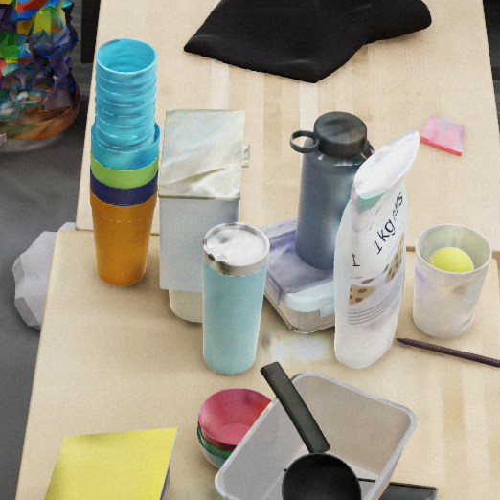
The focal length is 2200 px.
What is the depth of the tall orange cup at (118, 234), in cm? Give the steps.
Real size ≈ 7.3 cm
Opposite edges: (94, 234), (150, 235)
Size in the image = √((150 - 94)² + (235 - 234)²) = 56 px
Depth = focal length × real size / size in the image = 2200 × 7.3 / 56 = 286.8 cm
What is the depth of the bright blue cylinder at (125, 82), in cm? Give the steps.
Real size ≈ 14.2 cm
Opposite edges: (124, 152), (126, 38)
Size in the image = √((126 - 124)² + (152 - 38)²) = 114 px
Depth = focal length × real size / size in the image = 2200 × 14.2 / 114 = 274.0 cm
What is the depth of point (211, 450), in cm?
261.6
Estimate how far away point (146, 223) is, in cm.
283.7
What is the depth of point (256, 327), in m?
2.743
